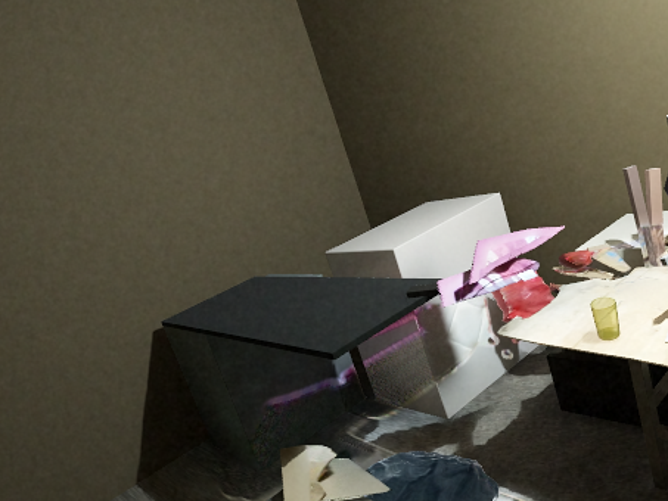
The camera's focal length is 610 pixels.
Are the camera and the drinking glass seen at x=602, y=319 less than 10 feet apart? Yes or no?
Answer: Yes
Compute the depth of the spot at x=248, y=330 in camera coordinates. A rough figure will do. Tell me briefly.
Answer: Estimated at 7 feet.
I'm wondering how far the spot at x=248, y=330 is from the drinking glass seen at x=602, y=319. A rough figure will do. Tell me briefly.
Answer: roughly 4 feet
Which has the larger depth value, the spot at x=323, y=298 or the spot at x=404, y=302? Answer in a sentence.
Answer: The spot at x=323, y=298 is farther.
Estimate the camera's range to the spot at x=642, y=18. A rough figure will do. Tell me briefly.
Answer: About 7 feet from the camera.
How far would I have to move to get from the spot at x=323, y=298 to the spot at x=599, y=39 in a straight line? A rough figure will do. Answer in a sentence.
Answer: It's about 4 feet.
